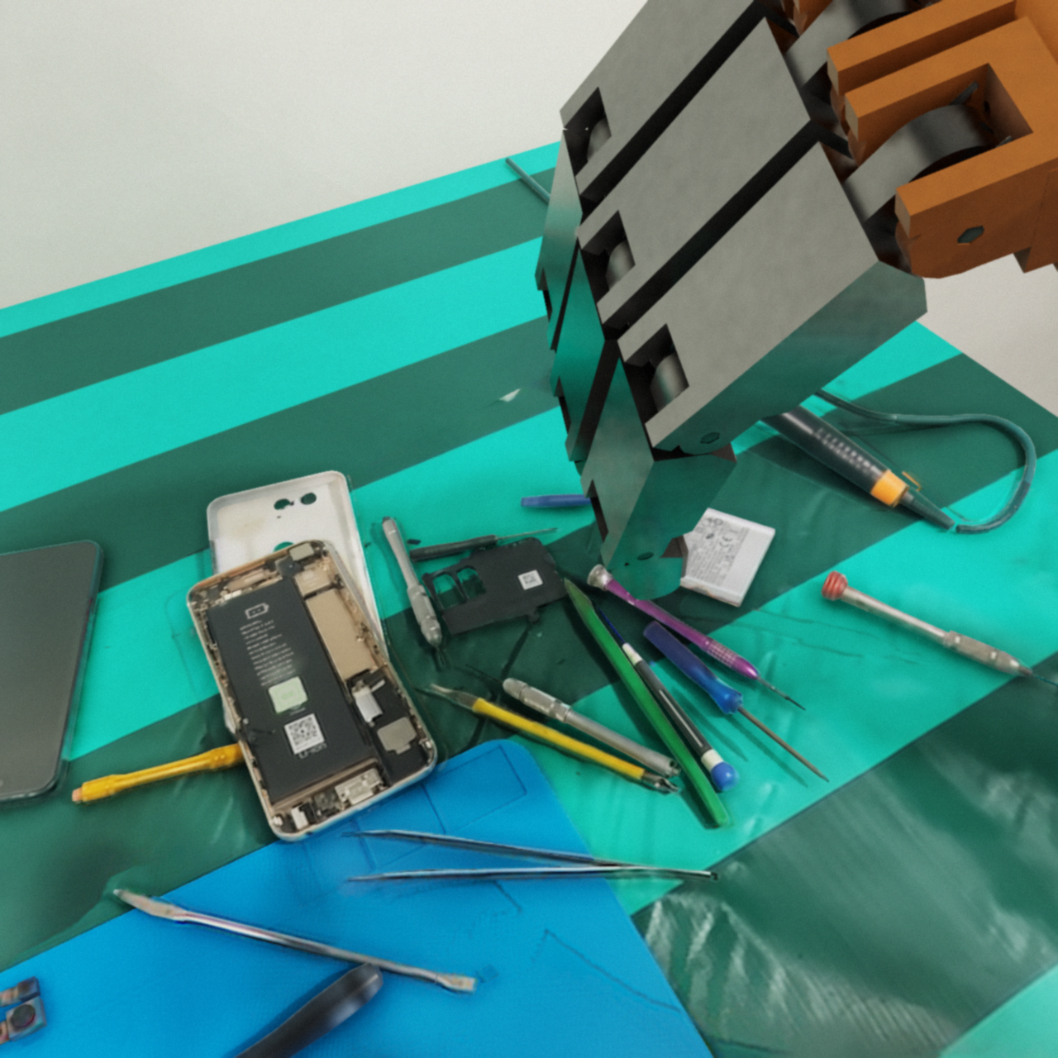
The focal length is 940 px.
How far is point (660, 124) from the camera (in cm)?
23.1
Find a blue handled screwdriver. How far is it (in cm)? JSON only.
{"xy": [651, 632], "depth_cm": 43.6}
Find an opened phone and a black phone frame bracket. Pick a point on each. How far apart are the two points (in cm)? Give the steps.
Opened phone: pixel (306, 650), depth ~ 43.7 cm
Black phone frame bracket: pixel (531, 581), depth ~ 46.9 cm
Gap in the image plane ~ 10.8 cm
Depth gap = 46.9 - 43.7 = 3.2 cm
Distance = sqrt(gap in the image plane**2 + depth gap**2) = sqrt(10.8**2 + 3.2**2) = 11.3 cm
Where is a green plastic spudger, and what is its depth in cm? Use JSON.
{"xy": [580, 601], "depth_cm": 45.5}
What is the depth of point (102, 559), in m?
0.497
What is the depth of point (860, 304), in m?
0.184
